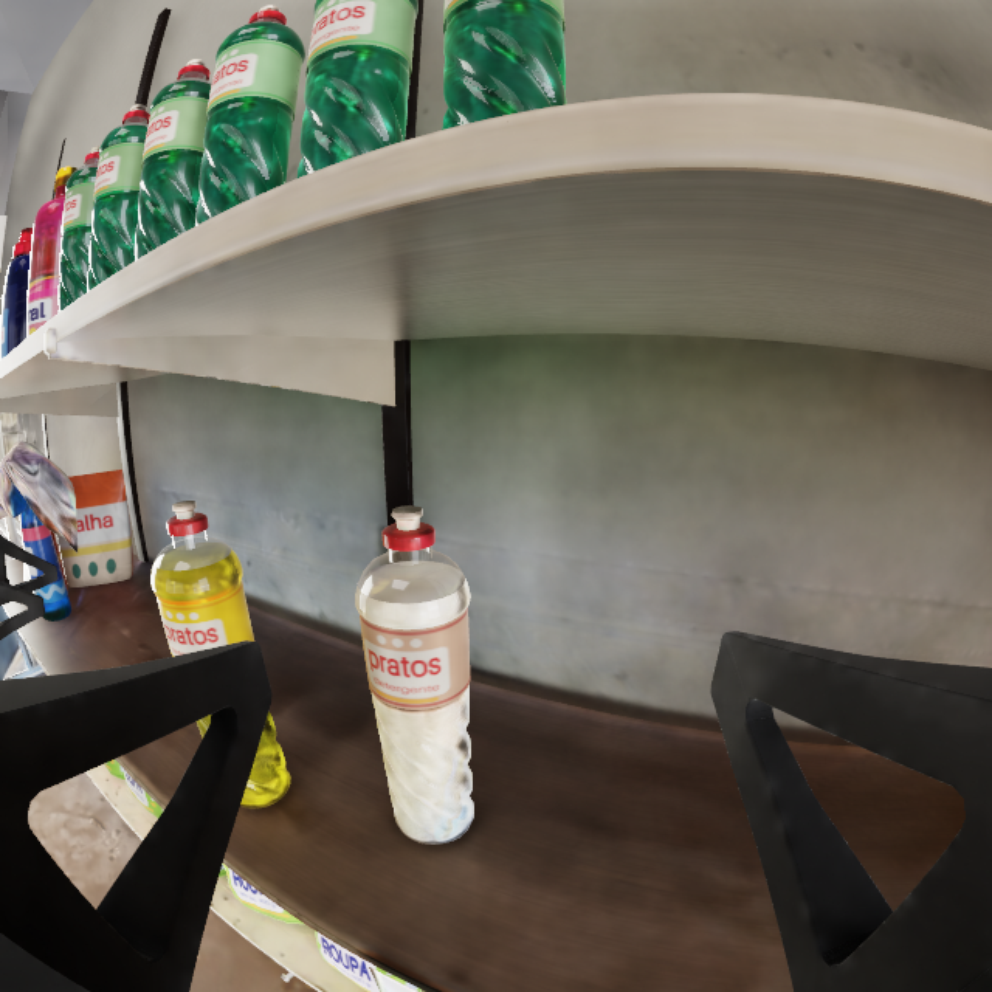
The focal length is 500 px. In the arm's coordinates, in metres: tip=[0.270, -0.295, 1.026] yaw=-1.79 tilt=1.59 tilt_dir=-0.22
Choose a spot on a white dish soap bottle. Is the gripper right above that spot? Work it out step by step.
White dish soap bottle: pixel (425, 631)
Spot straight below the gripper: below the image
Offset right in the image: about -0.034 m
Offset up in the image: about 0.144 m
Image right, in the arm's axes = (cos(yaw), sin(yaw)) = (cos(-1.79), sin(-1.79)) = (-0.217, -0.976)
Image up, in the arm's axes = (-sin(yaw), cos(yaw)) = (0.976, -0.217)
Move = offset right * image right + offset up * image up = -0.034 * (-0.217, -0.976) + 0.144 * (0.976, -0.217) = (0.148, 0.002) m
Goal = tip + move = (0.270, -0.295) + (0.148, 0.002) = (0.418, -0.293) m
Distance to move = sqrt(0.148^2 + 0.002^2) = 0.148 m
Lined up (within 0.02 m)? 0.148 >= 0.02, so no
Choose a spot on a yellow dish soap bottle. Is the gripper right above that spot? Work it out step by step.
Yellow dish soap bottle: pixel (189, 575)
Spot straight below the gripper: below the image
Offset right in the image: about -0.179 m
Offset up in the image: about 0.160 m
Image right, in the arm's axes = (cos(yaw), sin(yaw)) = (cos(-1.79), sin(-1.79)) = (-0.217, -0.976)
Image up, in the arm's axes = (-sin(yaw), cos(yaw)) = (0.976, -0.217)
Move = offset right * image right + offset up * image up = -0.179 * (-0.217, -0.976) + 0.160 * (0.976, -0.217) = (0.195, 0.140) m
Goal = tip + move = (0.270, -0.295) + (0.195, 0.140) = (0.465, -0.155) m
Distance to move = sqrt(0.195^2 + 0.140^2) = 0.240 m
Lined up (within 0.02 m)? 0.240 >= 0.02, so no
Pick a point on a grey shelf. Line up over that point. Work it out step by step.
Grey shelf: pixel (619, 247)
Spot straight below the gripper: below the image
Offset right in the image: about 0.034 m
Offset up in the image: about 0.050 m
Image right, in the arm's axes = (cos(yaw), sin(yaw)) = (cos(-1.79), sin(-1.79)) = (-0.217, -0.976)
Image up, in the arm's axes = (-sin(yaw), cos(yaw)) = (0.976, -0.217)
Move = offset right * image right + offset up * image up = 0.034 * (-0.217, -0.976) + 0.050 * (0.976, -0.217) = (0.041, -0.044) m
Goal = tip + move = (0.270, -0.295) + (0.041, -0.044) = (0.311, -0.339) m
Distance to move = sqrt(0.041^2 + (-0.044)^2) = 0.060 m
Already lined up (within 0.02 m)? 0.060 >= 0.02, so no
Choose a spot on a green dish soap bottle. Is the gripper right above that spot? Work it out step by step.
Green dish soap bottle: pixel (268, 56)
Spot straight below the gripper: below the image
Offset right in the image: about -0.139 m
Offset up in the image: about 0.187 m
Image right, in the arm's axes = (cos(yaw), sin(yaw)) = (cos(-1.79), sin(-1.79)) = (-0.217, -0.976)
Image up, in the arm's axes = (-sin(yaw), cos(yaw)) = (0.976, -0.217)
Move = offset right * image right + offset up * image up = -0.139 * (-0.217, -0.976) + 0.187 * (0.976, -0.217) = (0.213, 0.095) m
Goal = tip + move = (0.270, -0.295) + (0.213, 0.095) = (0.483, -0.200) m
Distance to move = sqrt(0.213^2 + 0.095^2) = 0.233 m
Lined up (within 0.02 m)? 0.233 >= 0.02, so no
